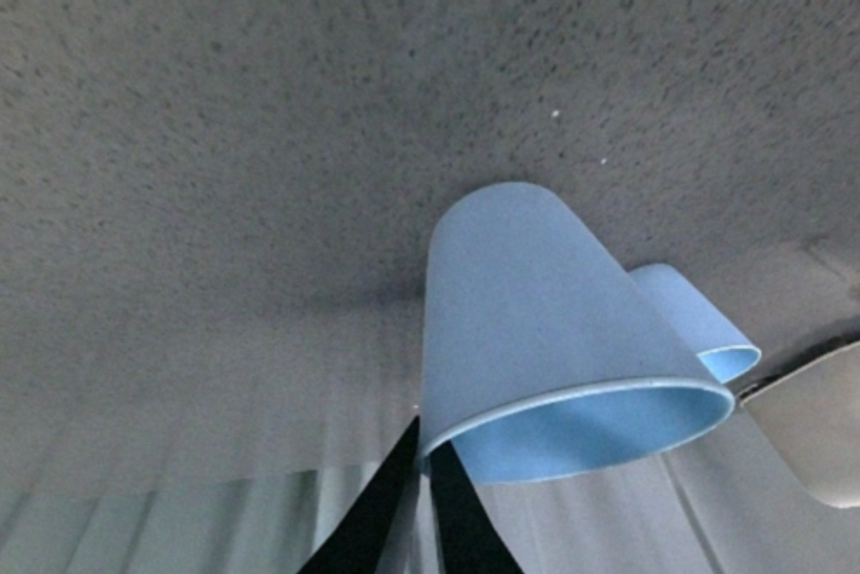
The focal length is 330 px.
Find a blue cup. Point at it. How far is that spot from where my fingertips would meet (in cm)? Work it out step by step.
Where the fingertips would meet: at (425, 422), depth ~ 9.7 cm
Blue cup: at (524, 384), depth ~ 6.2 cm
Forward = object depth - fingertip depth = 6.2 - 9.7 = -3.5 cm
Right of the fingertips ~ 2.1 cm
Down from the fingertips ~ -1.8 cm
Total distance = sqrt(forward**2 + right**2 + down**2) = sqrt((-3.5)**2 + 2.1**2 + (-1.8)**2) = 4.5 cm
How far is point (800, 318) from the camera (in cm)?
36.4
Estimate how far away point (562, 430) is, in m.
0.125
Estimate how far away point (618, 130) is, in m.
0.172
